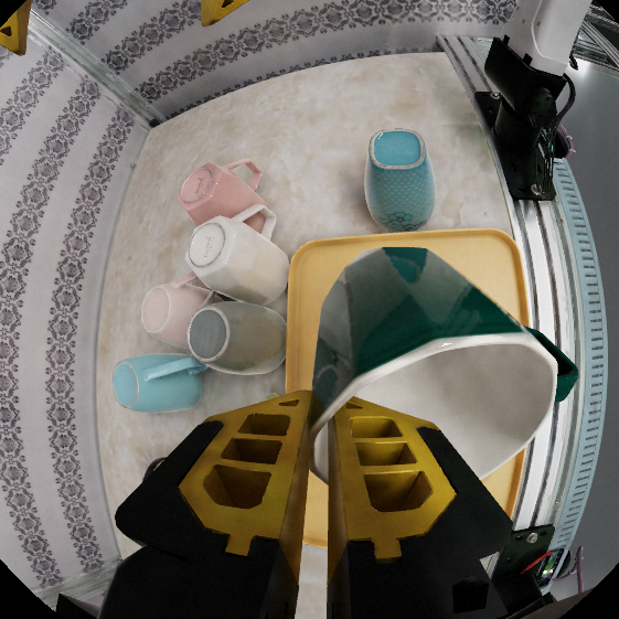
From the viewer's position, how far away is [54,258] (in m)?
0.39

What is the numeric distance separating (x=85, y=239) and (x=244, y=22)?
0.56 m

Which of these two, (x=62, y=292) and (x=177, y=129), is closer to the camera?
(x=62, y=292)

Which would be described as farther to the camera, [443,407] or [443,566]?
[443,407]

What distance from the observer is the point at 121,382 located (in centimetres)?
27.9

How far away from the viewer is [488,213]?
0.27 meters

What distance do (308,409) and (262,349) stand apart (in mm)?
205

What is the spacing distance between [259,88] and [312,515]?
708 mm

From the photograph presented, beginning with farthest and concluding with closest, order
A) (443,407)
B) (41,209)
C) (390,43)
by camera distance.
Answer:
(390,43) → (41,209) → (443,407)

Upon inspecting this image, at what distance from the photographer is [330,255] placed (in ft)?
1.06

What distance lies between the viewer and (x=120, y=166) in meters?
0.52

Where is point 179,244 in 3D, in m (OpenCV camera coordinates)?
(-0.211, -0.103, 0.414)

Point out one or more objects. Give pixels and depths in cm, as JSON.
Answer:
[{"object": "teal blue mug", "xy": [409, 171], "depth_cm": 20.8}, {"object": "white mug", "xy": [238, 273], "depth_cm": 25.9}, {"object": "gray mug", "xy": [253, 331], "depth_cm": 26.0}, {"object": "light blue mug", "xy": [152, 375], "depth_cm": 28.0}, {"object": "pink mug", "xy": [232, 192], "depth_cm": 28.1}]

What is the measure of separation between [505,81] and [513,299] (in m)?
0.23

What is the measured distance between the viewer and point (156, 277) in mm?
421

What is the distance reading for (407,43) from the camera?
1.194 feet

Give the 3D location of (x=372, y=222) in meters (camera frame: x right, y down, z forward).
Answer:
(0.075, -0.103, 0.317)

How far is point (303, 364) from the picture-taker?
31.5 centimetres
